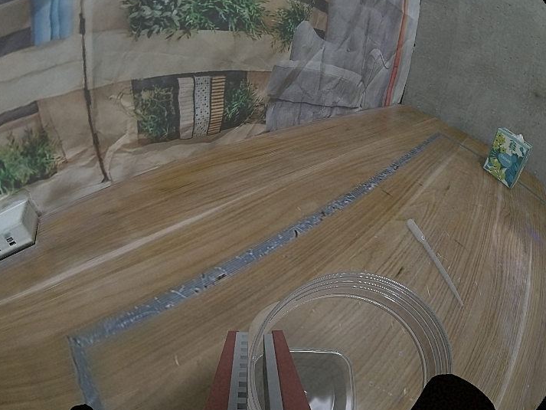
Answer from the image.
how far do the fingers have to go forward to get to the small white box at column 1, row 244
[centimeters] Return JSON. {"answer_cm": 15.6}
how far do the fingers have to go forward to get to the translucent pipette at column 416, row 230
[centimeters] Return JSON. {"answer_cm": 21.7}
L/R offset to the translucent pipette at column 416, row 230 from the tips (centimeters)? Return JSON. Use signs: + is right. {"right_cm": 23.5}
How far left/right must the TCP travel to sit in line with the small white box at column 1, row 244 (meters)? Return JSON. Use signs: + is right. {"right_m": -0.395}
